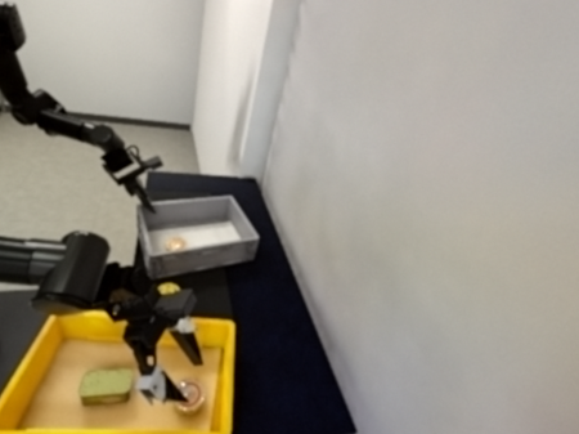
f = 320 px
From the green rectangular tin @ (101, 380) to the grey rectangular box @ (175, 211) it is 675mm.
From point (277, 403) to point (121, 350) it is 432mm.
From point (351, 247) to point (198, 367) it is 539mm.
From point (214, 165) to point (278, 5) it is 1413mm.
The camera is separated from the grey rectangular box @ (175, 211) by 1269mm.
